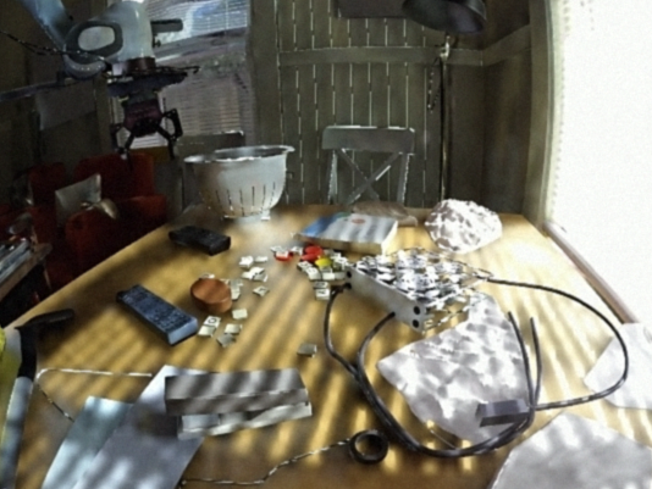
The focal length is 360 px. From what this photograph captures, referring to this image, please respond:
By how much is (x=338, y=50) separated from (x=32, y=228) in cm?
131.2

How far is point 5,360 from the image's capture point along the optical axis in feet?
1.066

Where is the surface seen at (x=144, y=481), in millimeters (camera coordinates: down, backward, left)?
(179, -207, 135)

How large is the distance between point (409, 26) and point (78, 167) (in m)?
1.883

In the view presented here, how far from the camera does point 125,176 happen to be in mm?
1633

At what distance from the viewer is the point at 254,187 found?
29.99 inches

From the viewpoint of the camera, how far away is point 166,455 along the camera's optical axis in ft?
0.773

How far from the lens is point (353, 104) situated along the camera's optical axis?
4.842 feet

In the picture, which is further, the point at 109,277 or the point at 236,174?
the point at 236,174

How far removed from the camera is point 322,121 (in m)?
1.527

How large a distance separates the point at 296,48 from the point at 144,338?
4.648ft

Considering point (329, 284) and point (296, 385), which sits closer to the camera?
point (296, 385)

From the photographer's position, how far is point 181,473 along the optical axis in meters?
0.220

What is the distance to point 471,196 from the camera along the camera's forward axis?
152.8 centimetres

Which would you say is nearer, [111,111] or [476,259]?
[476,259]

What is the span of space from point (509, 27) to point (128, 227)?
167.5 centimetres

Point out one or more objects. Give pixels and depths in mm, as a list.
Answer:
- black remote control (208,243): 632 mm
- white openwork container (385,295): 439 mm
- paper sheet (76,453): 221 mm

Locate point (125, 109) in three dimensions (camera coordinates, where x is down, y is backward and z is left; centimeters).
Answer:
(-26.4, -58.5, 38.0)
